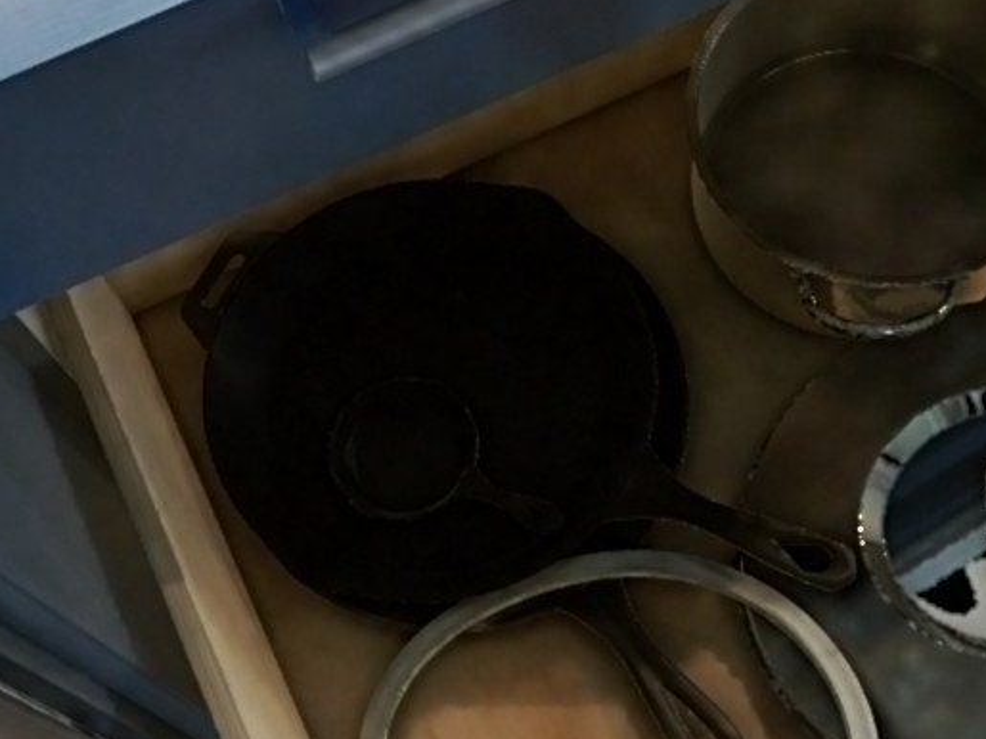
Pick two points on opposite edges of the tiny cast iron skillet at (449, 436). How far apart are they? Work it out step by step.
True size ≈ 6.8 cm
Edge pixels: (443, 506), (453, 392)
Apparent size = √((453 - 443)² + (506 - 392)²) = 114 px
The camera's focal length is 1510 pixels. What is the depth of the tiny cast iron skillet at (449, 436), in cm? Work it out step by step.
Distance from the camera = focal length × true size / apparent size = 1510 × 6.8 / 114 = 90.1 cm
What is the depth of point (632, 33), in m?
0.645
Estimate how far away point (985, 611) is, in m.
0.763
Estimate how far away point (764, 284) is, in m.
0.863
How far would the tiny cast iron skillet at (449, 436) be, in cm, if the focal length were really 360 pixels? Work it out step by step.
Distance from the camera = focal length × true size / apparent size = 360 × 6.8 / 114 = 21.5 cm
